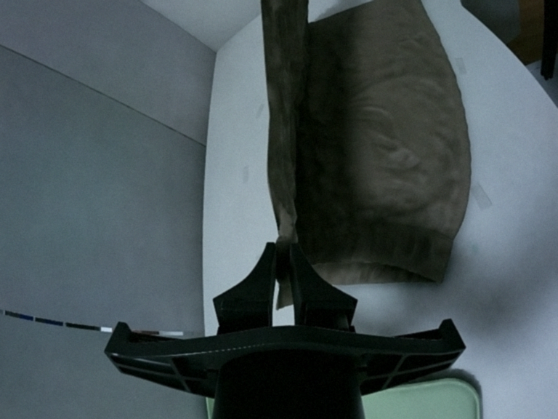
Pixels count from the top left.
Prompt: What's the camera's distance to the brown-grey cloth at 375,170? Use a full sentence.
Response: In camera coordinates, the brown-grey cloth at 375,170 has a depth of 29.7 centimetres.

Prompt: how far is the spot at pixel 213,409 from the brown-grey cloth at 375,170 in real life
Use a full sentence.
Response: The estimated distance from the spot at pixel 213,409 to the brown-grey cloth at 375,170 is 28.6 centimetres.

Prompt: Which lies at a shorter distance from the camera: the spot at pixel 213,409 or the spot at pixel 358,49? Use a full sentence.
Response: Measured from the camera, the closer of the spot at pixel 213,409 and the spot at pixel 358,49 is the spot at pixel 213,409.

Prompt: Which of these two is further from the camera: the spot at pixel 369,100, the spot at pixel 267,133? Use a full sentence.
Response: Depth comparison of the spot at pixel 369,100 and the spot at pixel 267,133: the farther is the spot at pixel 267,133.

